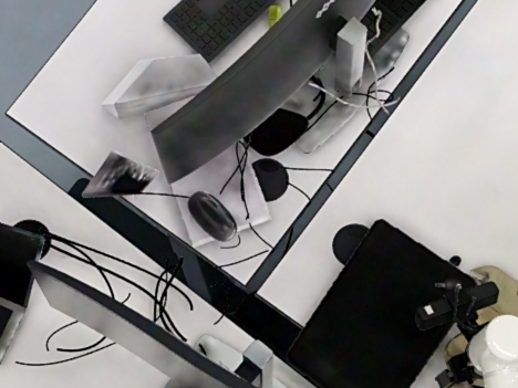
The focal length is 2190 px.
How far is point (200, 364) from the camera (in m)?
3.868
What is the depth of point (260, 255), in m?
4.368
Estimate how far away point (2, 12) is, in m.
5.278
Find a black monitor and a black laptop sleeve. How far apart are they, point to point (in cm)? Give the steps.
Black monitor: pixel (189, 145), depth: about 405.8 cm
Black laptop sleeve: pixel (345, 355), depth: about 428.0 cm
Gap in the image plane: about 49.0 cm
Depth gap = 428.0 - 405.8 = 22.2 cm
Straight-line distance = sqrt(gap in the image plane^2 + depth gap^2) = sqrt(49.0^2 + 22.2^2) = 53.8 cm
